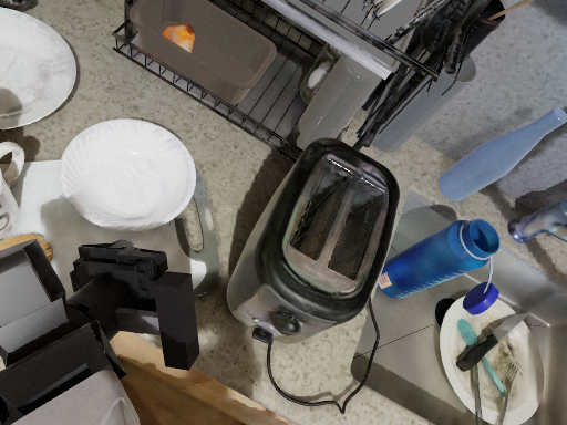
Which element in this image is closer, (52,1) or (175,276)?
(175,276)

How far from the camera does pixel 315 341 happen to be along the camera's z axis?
0.62m

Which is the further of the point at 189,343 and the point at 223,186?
the point at 223,186

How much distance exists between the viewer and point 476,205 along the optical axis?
860mm

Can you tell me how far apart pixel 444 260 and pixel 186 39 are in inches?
22.95

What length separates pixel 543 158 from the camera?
80.0 centimetres

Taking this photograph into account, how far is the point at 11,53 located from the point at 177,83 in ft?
0.85

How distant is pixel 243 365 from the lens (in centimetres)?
57.6

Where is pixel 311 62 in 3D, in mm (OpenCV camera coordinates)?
(57, -301, 815)

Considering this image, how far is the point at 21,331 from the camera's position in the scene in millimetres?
298

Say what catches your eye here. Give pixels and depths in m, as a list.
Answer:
- pale blue bottle (503,151): 0.707 m
- dirty plate (532,371): 0.903 m
- white bowl (103,182): 0.605 m
- dish rack (366,39): 0.500 m
- blue water bottle (423,262): 0.746 m
- toaster (311,223): 0.621 m

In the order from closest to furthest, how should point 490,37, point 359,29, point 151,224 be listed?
1. point 359,29
2. point 151,224
3. point 490,37

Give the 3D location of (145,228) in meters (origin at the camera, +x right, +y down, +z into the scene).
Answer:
(-0.188, 0.022, 0.554)

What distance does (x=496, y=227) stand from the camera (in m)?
0.85

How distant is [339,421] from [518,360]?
56.2cm

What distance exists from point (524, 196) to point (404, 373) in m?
0.46

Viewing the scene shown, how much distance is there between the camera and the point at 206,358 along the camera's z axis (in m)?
0.56

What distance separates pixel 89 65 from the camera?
0.69 metres
